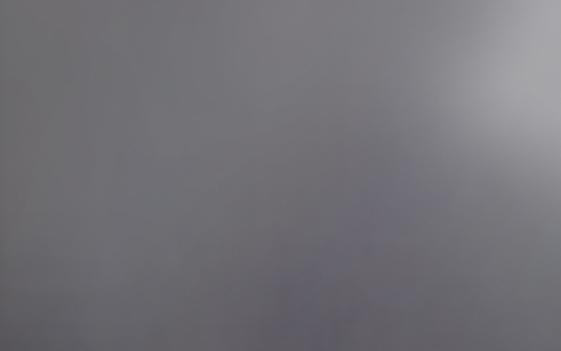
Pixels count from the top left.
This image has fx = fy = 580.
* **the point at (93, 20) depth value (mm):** 116
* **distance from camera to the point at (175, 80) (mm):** 114
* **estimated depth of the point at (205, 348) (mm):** 111
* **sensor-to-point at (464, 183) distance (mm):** 107
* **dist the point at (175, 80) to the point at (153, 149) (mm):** 14
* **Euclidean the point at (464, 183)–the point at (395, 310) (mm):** 27
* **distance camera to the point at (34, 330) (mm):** 114
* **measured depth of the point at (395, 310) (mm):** 107
